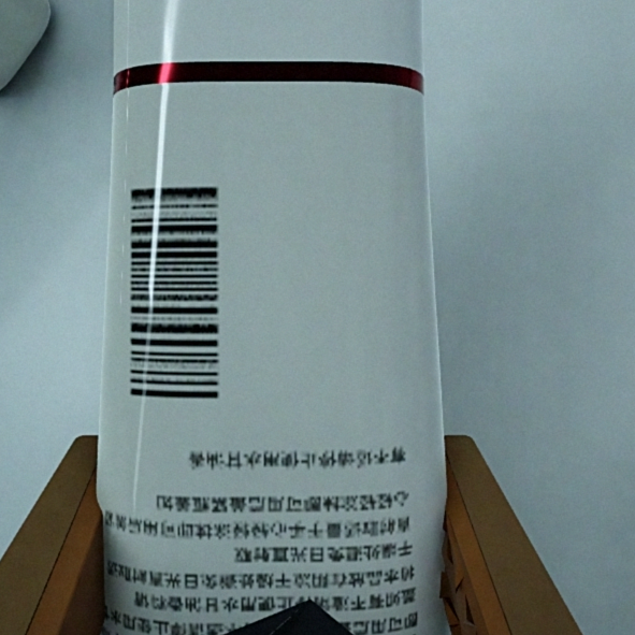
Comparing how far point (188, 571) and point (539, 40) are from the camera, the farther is point (539, 40).
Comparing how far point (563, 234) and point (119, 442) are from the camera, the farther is point (563, 234).
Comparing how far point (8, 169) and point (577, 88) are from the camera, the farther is point (8, 169).
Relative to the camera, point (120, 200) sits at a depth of 0.064 m.
